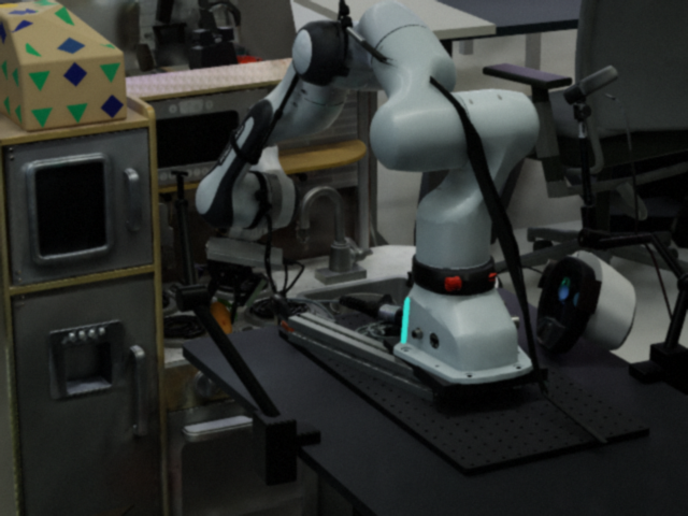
(1) Estimate depth: the appliance door at x=92, y=200. [m] Format: JSON
Solution: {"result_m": 3.15}
(2) Which one is more in the foreground, the spot at pixel x=132, y=491 or the spot at pixel x=473, y=216? Format: JSON
Solution: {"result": "spot at pixel x=473, y=216"}
(3) Quick one: depth of the grey door at x=66, y=434 in m? Format: JSON
Solution: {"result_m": 3.26}
(4) How far into the scene is the tap spout at x=339, y=208, counting from the camera in m? Format: JSON
Solution: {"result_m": 3.67}
(5) i need the depth for the spot at pixel x=552, y=156
[m] Format: JSON
Solution: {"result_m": 5.04}
(6) What depth would a depth sensor at the camera report for the spot at pixel x=578, y=421 in m? Format: JSON
Solution: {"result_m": 2.64}
